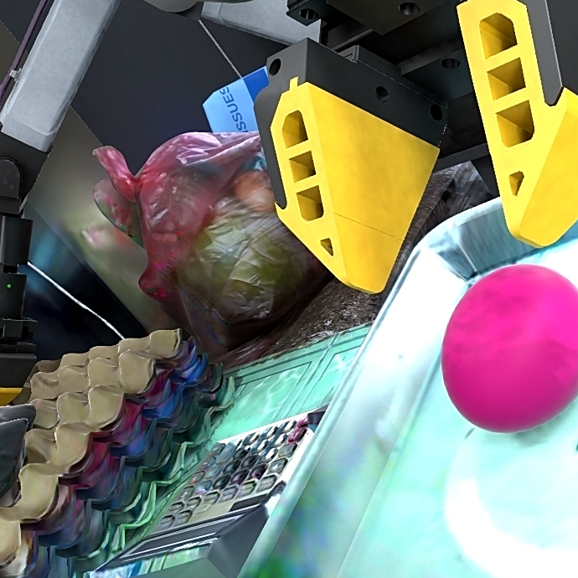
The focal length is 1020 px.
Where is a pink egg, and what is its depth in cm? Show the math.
Location: (534, 367)
Endpoints: (520, 264), (520, 432)
Span in the image = 432 - 264 = 168 px
True span ≈ 4.8 cm
Distance from the camera = focal length · true span / span in the image = 1020 · 4.8 / 168 = 29.1 cm
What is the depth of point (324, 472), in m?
0.324
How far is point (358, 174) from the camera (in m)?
0.312
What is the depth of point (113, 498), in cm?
88.8
